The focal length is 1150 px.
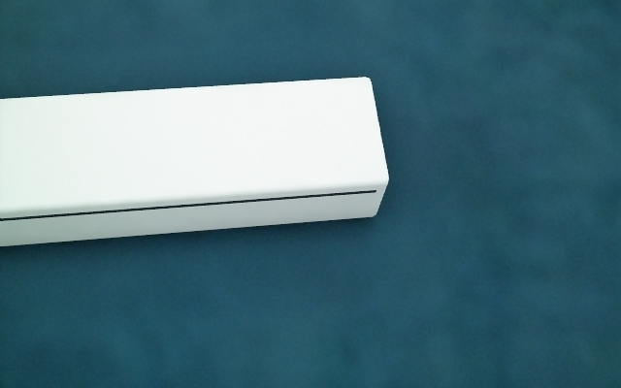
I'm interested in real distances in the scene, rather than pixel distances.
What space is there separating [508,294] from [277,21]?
10.1 cm

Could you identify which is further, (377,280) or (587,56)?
(587,56)

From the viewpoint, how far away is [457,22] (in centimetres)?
33.4

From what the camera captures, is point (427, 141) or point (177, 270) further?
point (427, 141)

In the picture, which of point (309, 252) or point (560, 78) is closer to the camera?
point (309, 252)

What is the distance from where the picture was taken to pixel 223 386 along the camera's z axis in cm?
27.9

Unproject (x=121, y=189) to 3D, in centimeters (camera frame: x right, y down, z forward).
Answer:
(-4.5, -0.1, 27.4)

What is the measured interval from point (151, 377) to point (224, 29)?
10.3cm

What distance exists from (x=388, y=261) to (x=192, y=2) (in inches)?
3.72

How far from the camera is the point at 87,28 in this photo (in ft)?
1.05

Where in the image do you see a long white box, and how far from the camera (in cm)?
[242, 147], 28.3 cm

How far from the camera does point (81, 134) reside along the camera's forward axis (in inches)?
11.01

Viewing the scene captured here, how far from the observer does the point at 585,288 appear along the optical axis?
0.30 meters

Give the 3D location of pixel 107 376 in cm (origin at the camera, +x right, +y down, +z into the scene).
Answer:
(-4.9, 4.4, 27.7)

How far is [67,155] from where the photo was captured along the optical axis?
0.28m

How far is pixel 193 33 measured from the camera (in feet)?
1.06

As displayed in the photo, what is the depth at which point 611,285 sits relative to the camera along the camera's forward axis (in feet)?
0.99
